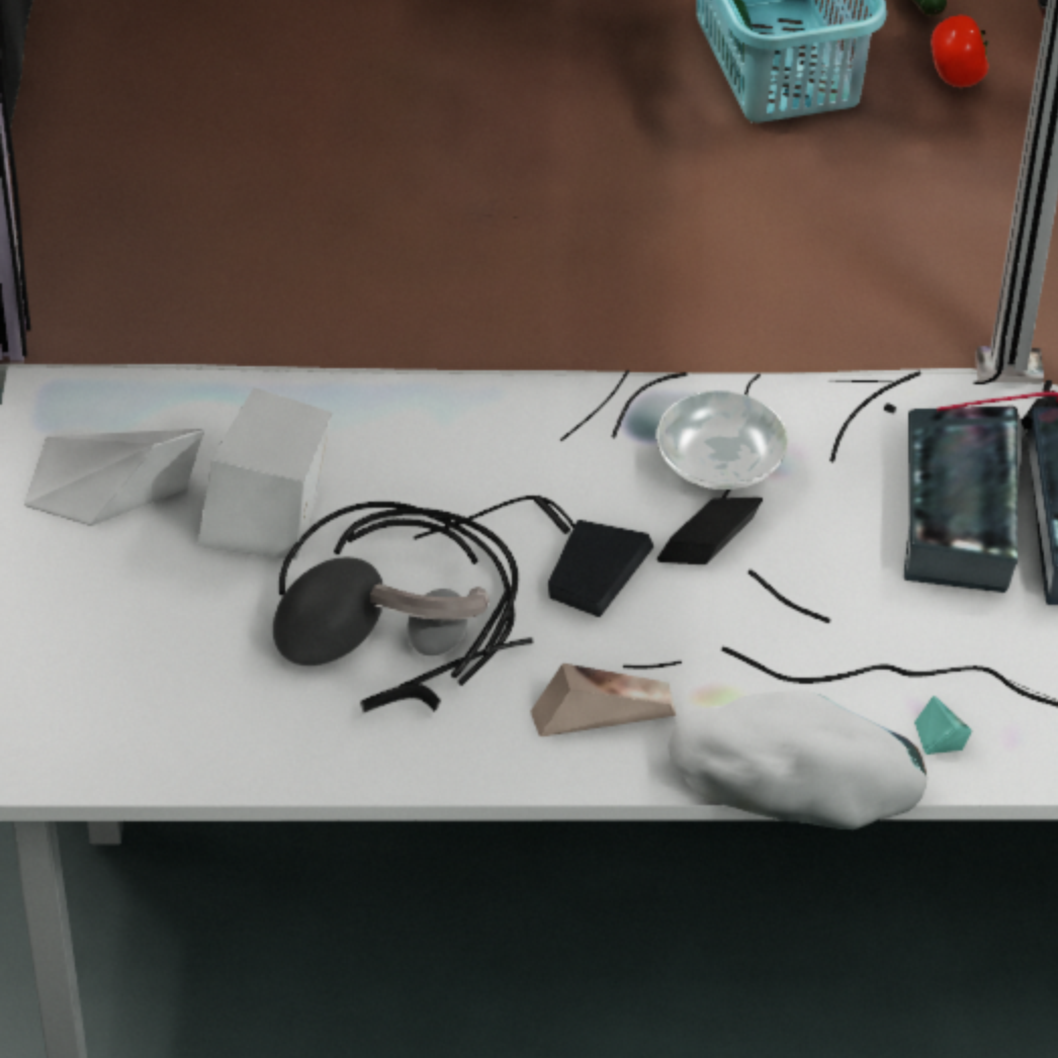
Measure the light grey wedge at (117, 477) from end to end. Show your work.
Real size ≈ 17.8 cm
Edge pixels: (30, 482), (189, 474)
Size in the image = √((189 - 30)² + (482 - 474)²) = 159 px
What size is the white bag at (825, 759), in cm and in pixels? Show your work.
Real size ≈ 26.7 cm
Edge pixels: (670, 736), (926, 774)
Size in the image = √((926 - 670)² + (774 - 736)²) = 259 px
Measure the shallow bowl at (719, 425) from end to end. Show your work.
Real size ≈ 14.8 cm
Edge pixels: (657, 439), (788, 439)
Size in the image = 788 - 657 = 131 px
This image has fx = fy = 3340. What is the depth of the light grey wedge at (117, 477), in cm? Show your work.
Distance = focal length × real size / size in the image = 3340 × 17.8 / 159 = 373.9 cm
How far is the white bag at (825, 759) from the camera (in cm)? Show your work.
Distance = focal length × real size / size in the image = 3340 × 26.7 / 259 = 344.3 cm
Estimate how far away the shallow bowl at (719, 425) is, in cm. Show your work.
Distance = focal length × real size / size in the image = 3340 × 14.8 / 131 = 377.3 cm
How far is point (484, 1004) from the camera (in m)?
4.143
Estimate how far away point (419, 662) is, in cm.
357.8
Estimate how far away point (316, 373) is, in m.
3.876
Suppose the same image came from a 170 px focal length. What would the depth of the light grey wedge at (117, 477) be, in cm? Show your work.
Distance = focal length × real size / size in the image = 170 × 17.8 / 159 = 19.0 cm
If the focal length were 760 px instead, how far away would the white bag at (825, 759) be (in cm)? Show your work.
Distance = focal length × real size / size in the image = 760 × 26.7 / 259 = 78.3 cm
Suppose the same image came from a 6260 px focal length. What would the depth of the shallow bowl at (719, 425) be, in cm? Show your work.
Distance = focal length × real size / size in the image = 6260 × 14.8 / 131 = 707.2 cm
